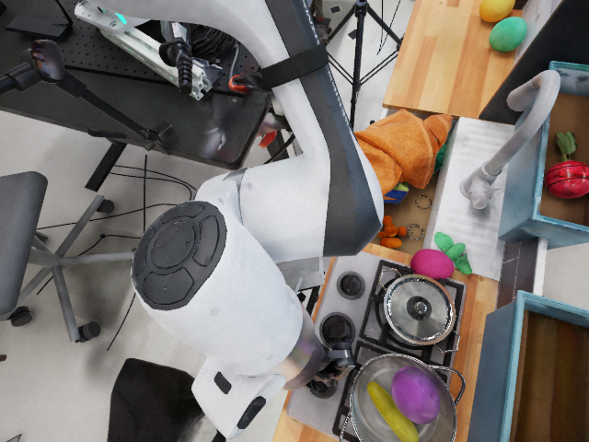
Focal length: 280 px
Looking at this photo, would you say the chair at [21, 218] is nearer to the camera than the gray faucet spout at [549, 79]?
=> Nope
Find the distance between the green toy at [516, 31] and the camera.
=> About 0.593 m
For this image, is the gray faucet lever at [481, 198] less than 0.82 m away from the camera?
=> Yep
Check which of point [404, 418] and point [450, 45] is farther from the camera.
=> Point [450, 45]
